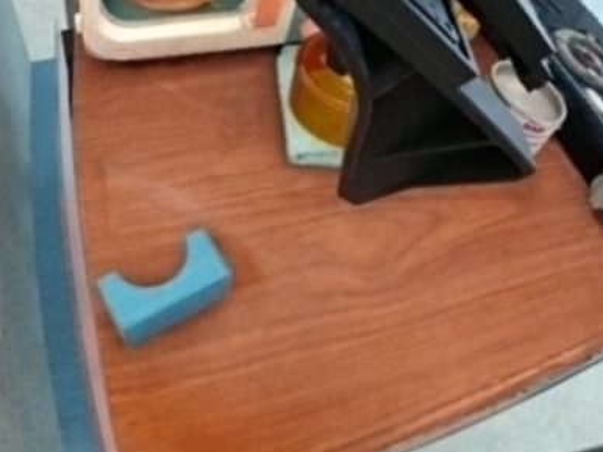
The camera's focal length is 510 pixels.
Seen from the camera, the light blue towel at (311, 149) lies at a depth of 33.2 cm.
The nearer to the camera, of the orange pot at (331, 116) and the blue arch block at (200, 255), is the blue arch block.
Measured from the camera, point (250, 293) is 27.9 cm away.
